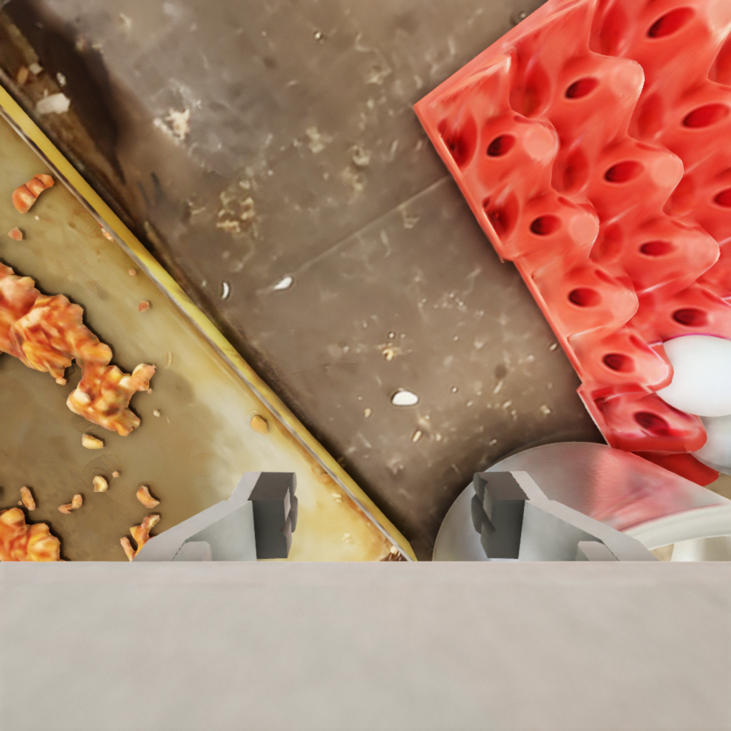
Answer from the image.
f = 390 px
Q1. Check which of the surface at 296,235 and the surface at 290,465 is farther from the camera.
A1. surface at 290,465

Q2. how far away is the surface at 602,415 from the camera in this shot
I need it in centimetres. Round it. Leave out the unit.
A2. 26

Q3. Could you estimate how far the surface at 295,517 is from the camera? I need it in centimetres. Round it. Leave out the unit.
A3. 11

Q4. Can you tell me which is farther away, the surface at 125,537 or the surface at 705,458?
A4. surface at 125,537

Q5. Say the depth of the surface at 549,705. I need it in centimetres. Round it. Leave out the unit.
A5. 4

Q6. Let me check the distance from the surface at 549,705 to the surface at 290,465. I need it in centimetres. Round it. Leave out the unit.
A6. 24

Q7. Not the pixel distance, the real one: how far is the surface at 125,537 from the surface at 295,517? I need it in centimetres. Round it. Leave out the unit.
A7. 23

